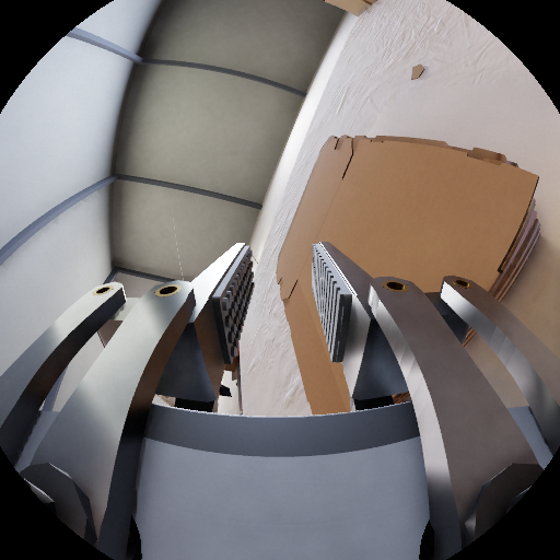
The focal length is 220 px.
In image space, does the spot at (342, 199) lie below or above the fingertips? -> above
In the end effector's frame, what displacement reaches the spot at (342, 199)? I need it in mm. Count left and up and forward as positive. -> [-61, 30, 129]
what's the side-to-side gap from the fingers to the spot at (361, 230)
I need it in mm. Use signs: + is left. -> -65
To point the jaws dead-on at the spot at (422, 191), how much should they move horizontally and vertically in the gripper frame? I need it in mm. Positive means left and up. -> [-88, 42]
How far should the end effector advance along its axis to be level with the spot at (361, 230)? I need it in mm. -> 80
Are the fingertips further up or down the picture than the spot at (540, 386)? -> up
